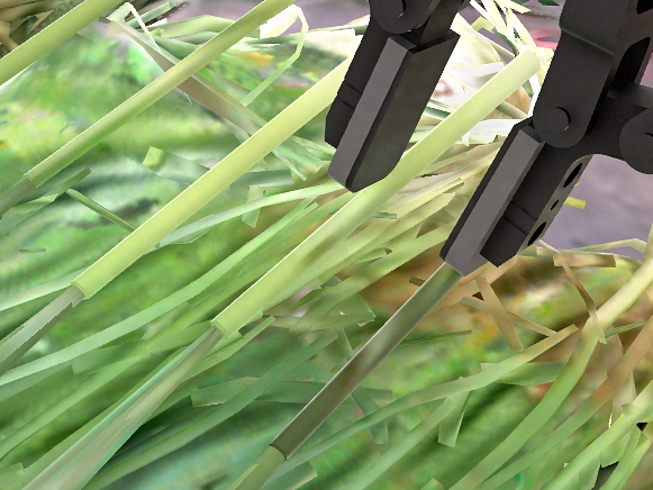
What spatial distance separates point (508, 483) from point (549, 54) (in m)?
0.140

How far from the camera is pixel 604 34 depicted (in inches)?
14.08

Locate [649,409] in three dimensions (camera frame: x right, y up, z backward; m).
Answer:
(0.079, -0.040, -0.456)

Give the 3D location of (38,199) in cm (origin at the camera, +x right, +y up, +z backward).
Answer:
(-7.2, 1.1, -46.4)

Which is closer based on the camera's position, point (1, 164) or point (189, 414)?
point (189, 414)

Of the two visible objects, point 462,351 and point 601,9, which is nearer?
point 601,9

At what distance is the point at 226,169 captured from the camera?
0.458 metres

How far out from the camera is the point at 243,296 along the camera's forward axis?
437 millimetres

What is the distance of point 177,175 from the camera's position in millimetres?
475

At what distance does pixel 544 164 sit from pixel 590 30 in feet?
0.115

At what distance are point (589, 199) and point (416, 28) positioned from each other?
1.546ft

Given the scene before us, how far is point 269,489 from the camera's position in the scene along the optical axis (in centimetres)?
42.6

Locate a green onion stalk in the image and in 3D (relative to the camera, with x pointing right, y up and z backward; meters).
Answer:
[9, 200], at (-0.076, 0.011, -0.445)

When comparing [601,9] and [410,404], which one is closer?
[601,9]

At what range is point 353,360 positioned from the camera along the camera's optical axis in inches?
16.97

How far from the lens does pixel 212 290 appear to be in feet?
1.497

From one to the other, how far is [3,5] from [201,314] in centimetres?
75.5

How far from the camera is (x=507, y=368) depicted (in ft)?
1.496
